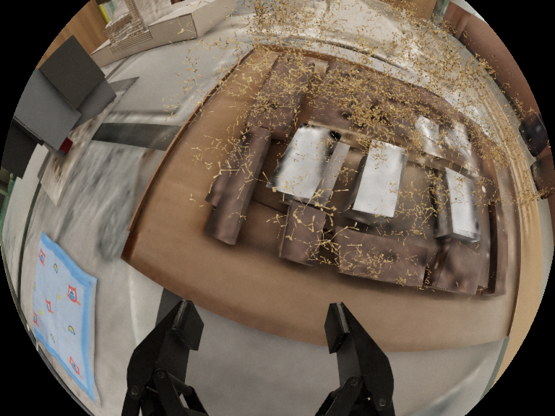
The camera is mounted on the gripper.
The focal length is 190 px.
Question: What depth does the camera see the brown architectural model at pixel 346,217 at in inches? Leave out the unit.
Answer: 7.0

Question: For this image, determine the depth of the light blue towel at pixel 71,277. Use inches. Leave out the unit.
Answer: 6.5

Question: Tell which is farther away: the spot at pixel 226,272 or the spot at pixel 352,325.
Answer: spot at pixel 226,272

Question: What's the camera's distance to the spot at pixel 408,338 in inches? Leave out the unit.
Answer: 5.5

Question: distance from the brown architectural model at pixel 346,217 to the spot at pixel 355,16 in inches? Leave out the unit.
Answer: 23.9

